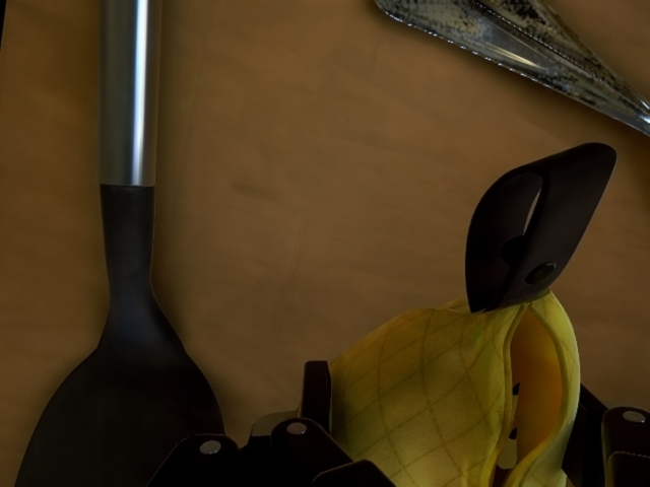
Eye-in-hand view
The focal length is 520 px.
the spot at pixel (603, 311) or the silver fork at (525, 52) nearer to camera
the silver fork at (525, 52)
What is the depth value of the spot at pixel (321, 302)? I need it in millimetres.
226 mm
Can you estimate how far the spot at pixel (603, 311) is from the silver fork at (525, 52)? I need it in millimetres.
117 mm
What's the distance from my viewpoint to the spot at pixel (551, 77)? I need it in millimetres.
199 mm
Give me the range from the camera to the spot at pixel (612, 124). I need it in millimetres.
213 mm
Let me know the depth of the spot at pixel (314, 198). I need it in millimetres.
216 mm
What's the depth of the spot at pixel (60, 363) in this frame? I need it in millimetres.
229 mm
